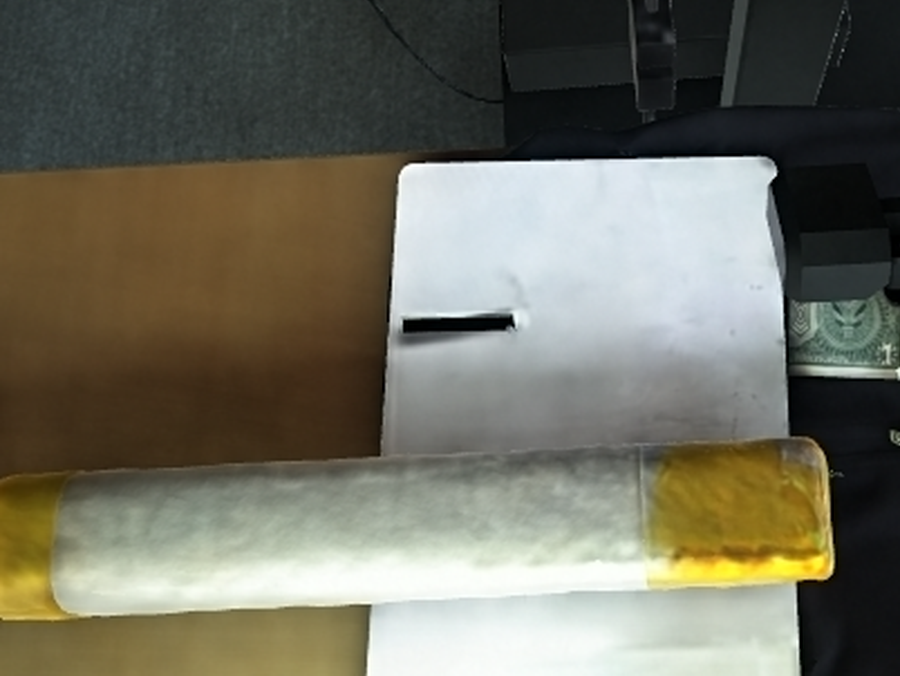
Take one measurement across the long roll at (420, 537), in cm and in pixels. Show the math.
Real size ≈ 6.3 cm
Edge pixels: (416, 454), (423, 599)
Apparent size = sqrt((423 - 416)^2 + (599 - 454)^2) = 145 px
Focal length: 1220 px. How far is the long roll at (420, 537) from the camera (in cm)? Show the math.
Depth = focal length * real size / apparent size = 1220 * 6.3 / 145 = 53.0 cm
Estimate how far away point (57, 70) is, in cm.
150.9
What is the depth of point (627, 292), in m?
0.617
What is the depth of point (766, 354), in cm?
60.2
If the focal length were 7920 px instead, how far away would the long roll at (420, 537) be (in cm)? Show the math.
Depth = focal length * real size / apparent size = 7920 * 6.3 / 145 = 344.1 cm
